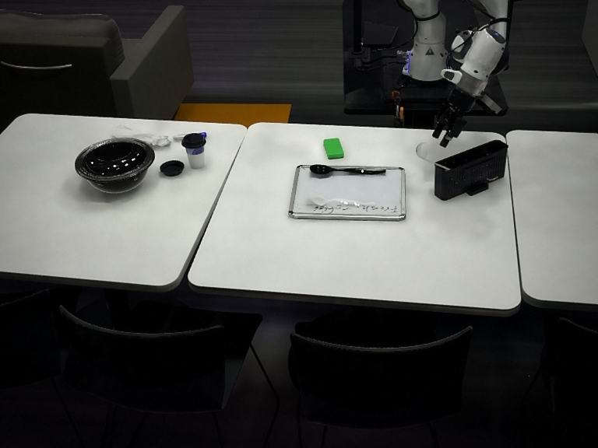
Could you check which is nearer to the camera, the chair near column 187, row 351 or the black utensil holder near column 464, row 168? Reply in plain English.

The chair is nearer.

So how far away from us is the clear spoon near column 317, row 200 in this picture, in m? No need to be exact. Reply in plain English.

I'd estimate 2.5 meters.

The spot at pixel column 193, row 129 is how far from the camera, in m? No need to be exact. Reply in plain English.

2.9 meters from the camera.

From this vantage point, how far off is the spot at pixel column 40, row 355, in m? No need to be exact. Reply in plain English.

Estimated at 2.2 meters.

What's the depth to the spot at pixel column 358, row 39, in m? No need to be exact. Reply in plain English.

Its depth is about 3.2 meters.

